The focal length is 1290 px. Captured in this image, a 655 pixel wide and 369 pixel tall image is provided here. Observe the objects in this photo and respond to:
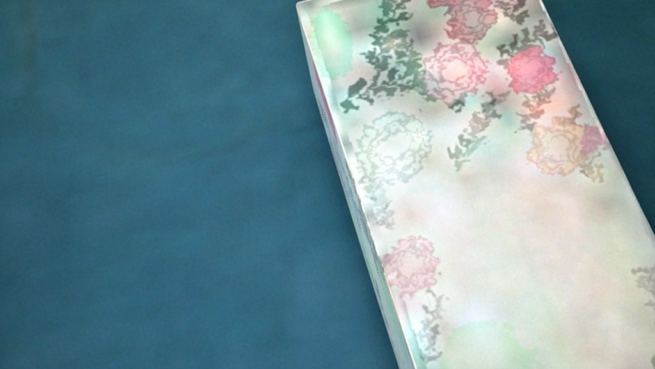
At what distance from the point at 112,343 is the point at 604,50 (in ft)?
0.51

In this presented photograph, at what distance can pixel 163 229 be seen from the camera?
33.7 cm

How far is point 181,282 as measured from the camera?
328 millimetres

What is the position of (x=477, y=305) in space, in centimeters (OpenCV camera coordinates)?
(3.2, 2.6, 27.4)

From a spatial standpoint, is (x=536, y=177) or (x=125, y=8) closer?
(x=536, y=177)

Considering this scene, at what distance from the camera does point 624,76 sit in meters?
0.35

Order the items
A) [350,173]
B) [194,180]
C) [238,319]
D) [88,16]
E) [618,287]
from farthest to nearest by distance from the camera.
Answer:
1. [88,16]
2. [194,180]
3. [238,319]
4. [350,173]
5. [618,287]

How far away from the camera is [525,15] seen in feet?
1.03

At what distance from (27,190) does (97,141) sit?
23mm

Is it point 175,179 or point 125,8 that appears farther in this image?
point 125,8

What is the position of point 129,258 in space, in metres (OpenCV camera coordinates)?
(-0.051, 0.019, 0.333)

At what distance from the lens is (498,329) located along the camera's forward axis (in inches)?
10.64

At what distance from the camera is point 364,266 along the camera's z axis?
1.069 ft

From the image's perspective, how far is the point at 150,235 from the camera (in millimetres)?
337

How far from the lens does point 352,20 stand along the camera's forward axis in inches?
12.55

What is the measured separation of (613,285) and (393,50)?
0.263 ft

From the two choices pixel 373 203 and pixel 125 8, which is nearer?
pixel 373 203

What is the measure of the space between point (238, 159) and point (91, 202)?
0.04 meters

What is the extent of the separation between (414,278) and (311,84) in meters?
0.10

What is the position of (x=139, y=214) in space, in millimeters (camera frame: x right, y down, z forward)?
(-50, 8, 340)

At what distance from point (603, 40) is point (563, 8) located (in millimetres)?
16

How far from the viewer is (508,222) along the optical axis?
284 mm

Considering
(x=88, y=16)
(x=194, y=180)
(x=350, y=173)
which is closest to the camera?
(x=350, y=173)
